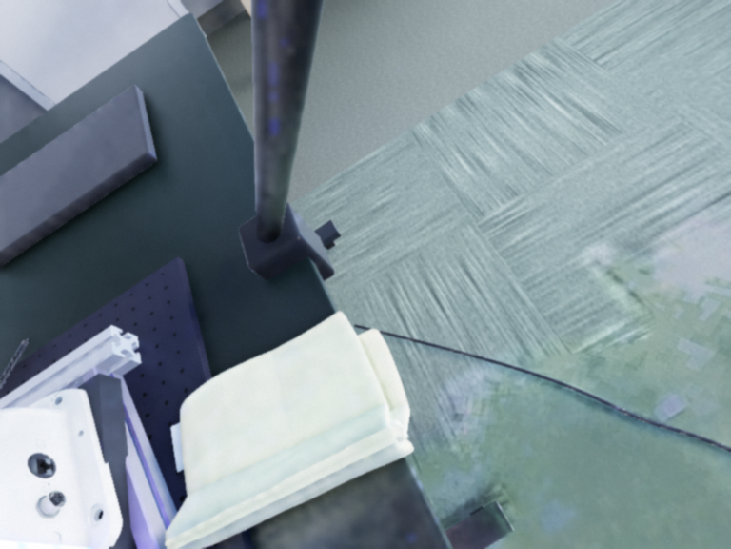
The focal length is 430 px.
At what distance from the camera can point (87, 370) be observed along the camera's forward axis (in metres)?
0.46

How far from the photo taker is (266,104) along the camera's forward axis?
0.705 feet

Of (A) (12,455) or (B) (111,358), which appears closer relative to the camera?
(A) (12,455)

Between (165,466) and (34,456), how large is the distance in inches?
4.25

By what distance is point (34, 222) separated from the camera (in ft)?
2.34

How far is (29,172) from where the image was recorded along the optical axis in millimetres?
815

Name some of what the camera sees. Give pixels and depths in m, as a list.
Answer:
- cloth (259, 464): 0.359 m
- dark grey rectangular block (128, 152): 0.712 m

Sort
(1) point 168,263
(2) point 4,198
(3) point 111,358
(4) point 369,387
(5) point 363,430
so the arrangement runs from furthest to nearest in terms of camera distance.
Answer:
(2) point 4,198 → (1) point 168,263 → (3) point 111,358 → (4) point 369,387 → (5) point 363,430

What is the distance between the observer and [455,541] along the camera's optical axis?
0.85 m

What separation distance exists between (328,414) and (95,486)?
19.7 cm

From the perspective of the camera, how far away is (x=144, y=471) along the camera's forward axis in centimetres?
40.4

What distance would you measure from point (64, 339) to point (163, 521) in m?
0.31

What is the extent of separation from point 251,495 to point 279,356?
12.9 cm

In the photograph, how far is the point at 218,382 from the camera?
415 millimetres

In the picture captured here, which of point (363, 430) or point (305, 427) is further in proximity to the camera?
point (305, 427)

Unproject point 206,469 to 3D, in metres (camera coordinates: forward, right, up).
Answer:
(0.375, -0.141, -0.172)

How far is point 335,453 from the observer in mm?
314

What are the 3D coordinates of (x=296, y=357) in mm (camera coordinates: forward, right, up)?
(409, -66, -80)
